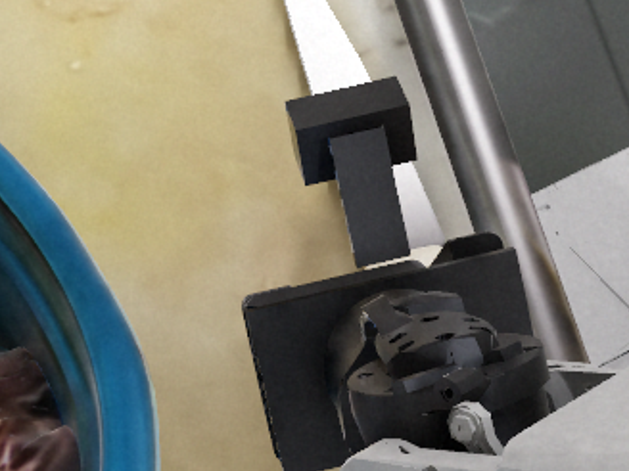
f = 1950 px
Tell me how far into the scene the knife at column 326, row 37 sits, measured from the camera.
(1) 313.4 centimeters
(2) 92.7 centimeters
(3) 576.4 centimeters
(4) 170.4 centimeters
(2)
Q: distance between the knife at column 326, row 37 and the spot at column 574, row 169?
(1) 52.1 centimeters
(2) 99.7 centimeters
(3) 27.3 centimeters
(2)
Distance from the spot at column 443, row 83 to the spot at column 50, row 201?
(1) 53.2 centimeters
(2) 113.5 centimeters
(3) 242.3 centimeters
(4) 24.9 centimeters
(4)
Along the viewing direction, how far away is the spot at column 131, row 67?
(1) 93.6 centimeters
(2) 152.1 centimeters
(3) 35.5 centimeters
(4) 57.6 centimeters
(1)
